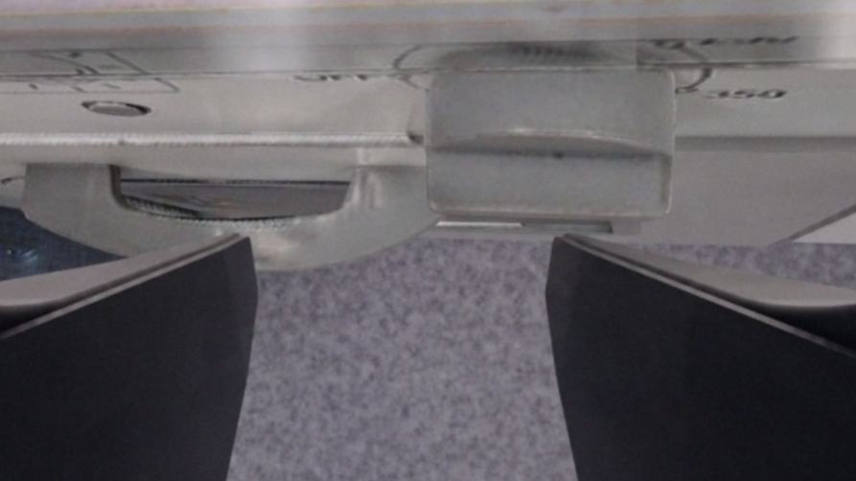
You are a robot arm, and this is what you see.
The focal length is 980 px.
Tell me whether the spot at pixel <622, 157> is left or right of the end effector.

right

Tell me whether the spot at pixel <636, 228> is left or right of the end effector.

right

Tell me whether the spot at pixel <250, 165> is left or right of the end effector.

left

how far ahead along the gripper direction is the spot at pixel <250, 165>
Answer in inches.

4.4 inches

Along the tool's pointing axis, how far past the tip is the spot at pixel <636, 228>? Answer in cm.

19.5 centimeters

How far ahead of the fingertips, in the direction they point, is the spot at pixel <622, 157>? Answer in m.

0.031 meters

